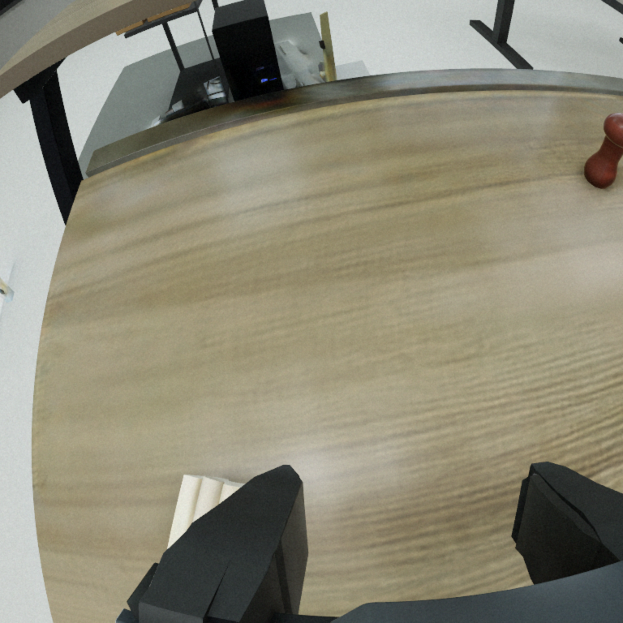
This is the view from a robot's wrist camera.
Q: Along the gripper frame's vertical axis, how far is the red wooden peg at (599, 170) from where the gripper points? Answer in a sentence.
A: It's 133 mm up in the gripper's frame.
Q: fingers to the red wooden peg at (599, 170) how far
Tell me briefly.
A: approx 247 mm
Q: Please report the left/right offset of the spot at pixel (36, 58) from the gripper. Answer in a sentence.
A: I'd say 222 mm left.
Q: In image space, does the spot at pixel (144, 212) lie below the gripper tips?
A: No.
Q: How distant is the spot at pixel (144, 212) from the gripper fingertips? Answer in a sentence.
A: That's about 255 mm.
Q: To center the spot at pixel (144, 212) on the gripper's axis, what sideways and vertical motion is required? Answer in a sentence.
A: Move the gripper 169 mm left and 105 mm up.
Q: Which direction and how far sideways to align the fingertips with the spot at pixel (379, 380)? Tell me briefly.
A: Approximately 5 mm left.
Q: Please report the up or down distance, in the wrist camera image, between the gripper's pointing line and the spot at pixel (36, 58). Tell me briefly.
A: Around 204 mm up, I think.
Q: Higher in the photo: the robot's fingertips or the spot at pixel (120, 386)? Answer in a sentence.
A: The spot at pixel (120, 386) is higher in the photo.
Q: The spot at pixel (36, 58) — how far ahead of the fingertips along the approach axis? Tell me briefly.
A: Approx. 72 mm.
